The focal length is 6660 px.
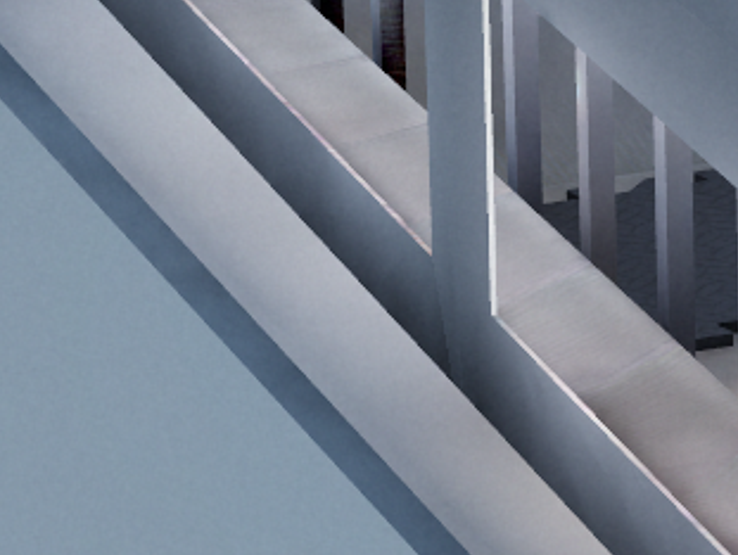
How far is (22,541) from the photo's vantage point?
4219 mm

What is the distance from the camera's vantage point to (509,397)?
343.4cm

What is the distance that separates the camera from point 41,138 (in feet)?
13.26

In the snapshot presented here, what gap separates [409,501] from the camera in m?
3.47

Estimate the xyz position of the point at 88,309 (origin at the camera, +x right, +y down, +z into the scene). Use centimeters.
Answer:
(-16.7, 1.9, 397.6)

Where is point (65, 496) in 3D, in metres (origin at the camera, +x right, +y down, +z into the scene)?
(-0.187, 0.135, 4.095)

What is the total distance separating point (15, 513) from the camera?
4.23 meters

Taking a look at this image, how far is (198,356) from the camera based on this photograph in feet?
12.32

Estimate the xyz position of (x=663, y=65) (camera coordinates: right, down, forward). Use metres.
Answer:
(0.138, -0.099, 3.123)

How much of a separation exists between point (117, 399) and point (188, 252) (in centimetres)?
14.0

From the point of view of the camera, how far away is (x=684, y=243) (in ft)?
12.27

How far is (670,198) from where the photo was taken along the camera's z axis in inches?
146.74

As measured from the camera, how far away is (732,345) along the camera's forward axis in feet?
13.85

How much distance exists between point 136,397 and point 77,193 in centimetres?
14.3
